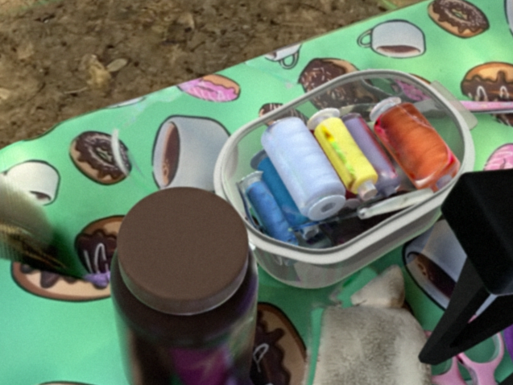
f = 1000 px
(1) how long the white thread spool near (296, 159) in real life
Give it in meters.
Solution: 0.067
(2) narrower than 0.05 m, the white thread spool near (296, 159)? True or false?
Solution: true
(3) how far between the orange thread spool near (434, 163) and the white thread spool near (296, 159)
Give it in meters.
Solution: 0.084
(4) the yellow thread spool near (330, 139) how wide
Give it in meters.
Solution: 0.020
(5) How long would the yellow thread spool near (330, 139) be if I held it up to a ruler, in meters?
Solution: 0.065
(6) What's the depth to the orange thread spool near (434, 163), in meters?
Solution: 0.606
